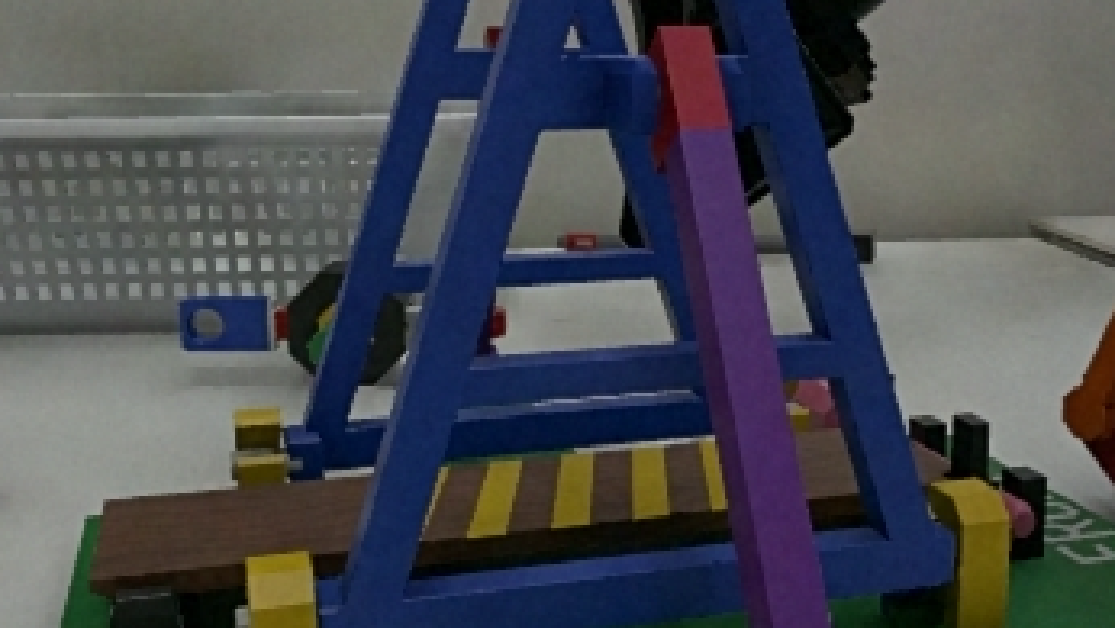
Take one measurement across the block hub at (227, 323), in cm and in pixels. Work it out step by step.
True size ~ 4.5 cm
Edges: (180, 323), (286, 323)
Apparent size = 286 - 180 = 106 px
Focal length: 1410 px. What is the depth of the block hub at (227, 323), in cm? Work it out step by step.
Distance = focal length * true size / apparent size = 1410 * 4.5 / 106 = 59.9 cm
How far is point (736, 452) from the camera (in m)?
0.231
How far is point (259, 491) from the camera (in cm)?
35.8
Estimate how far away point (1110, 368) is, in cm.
38.8
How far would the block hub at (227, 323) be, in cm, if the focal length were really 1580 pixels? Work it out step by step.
Distance = focal length * true size / apparent size = 1580 * 4.5 / 106 = 67.1 cm
